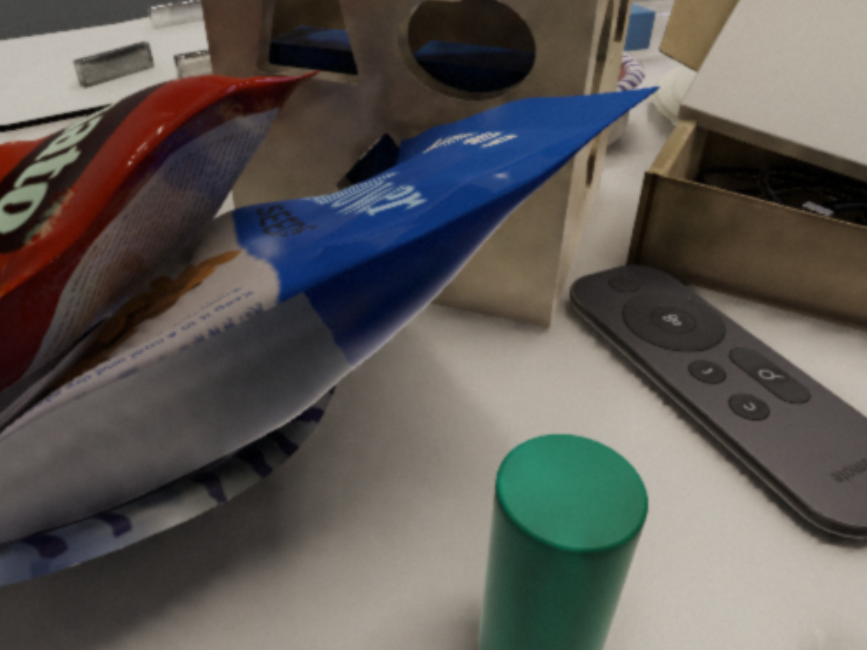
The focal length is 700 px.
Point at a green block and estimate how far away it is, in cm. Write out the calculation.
Position in the image: (539, 623)
Edge pixels: (486, 563), (625, 578)
Size in pixels = sqrt((625 - 486)**2 + (578 - 563)**2) = 140 px
Actual size ~ 2.8 cm
Distance = focal length * actual size / size in pixels = 700 * 2.8 / 140 = 14.0 cm
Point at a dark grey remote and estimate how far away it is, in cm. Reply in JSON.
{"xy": [819, 480], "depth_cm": 20.8}
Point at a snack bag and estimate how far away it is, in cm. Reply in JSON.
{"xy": [117, 407], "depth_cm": 12.9}
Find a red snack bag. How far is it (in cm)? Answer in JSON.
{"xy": [56, 207], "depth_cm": 15.2}
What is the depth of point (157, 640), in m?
0.173
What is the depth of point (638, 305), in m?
0.279
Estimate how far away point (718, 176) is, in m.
0.392
